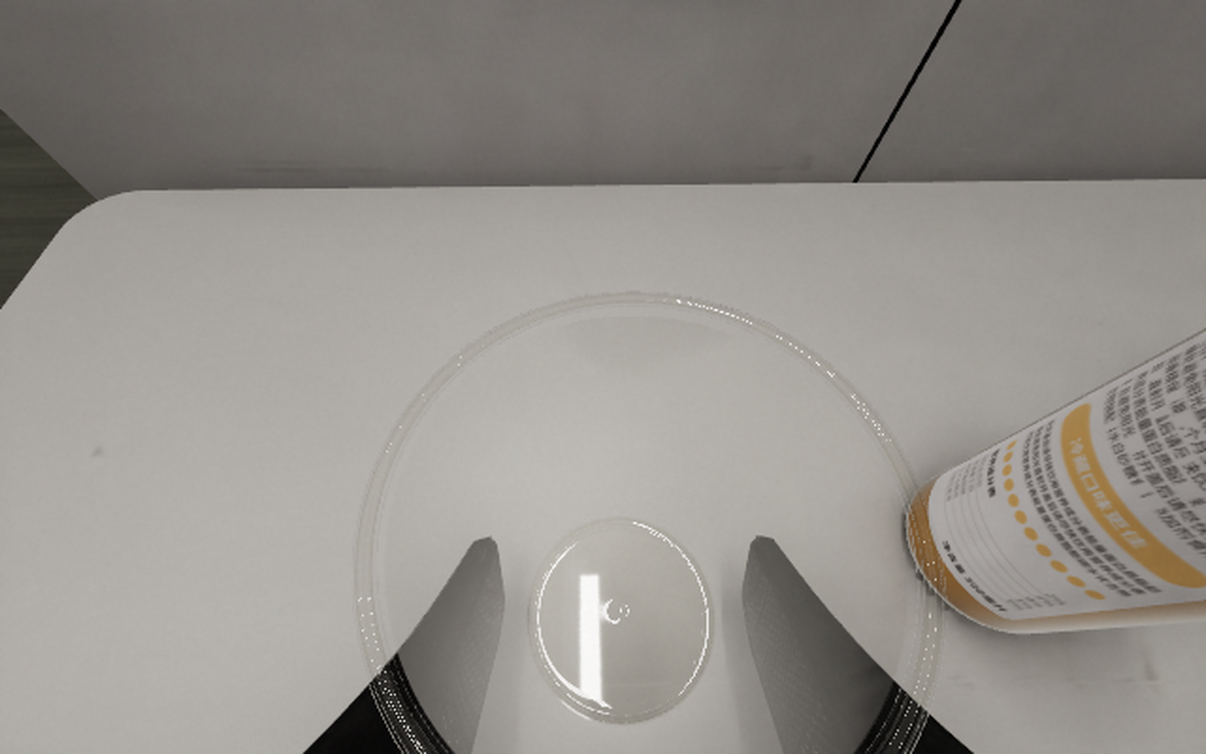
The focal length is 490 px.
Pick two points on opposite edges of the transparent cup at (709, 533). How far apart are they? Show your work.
Actual span ≈ 7.1 cm
Opposite edges: (386, 533), (902, 533)
Apparent span = 902 - 386 = 516 px
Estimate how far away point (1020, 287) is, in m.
0.224
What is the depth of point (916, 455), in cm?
18.1
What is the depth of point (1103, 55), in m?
0.210
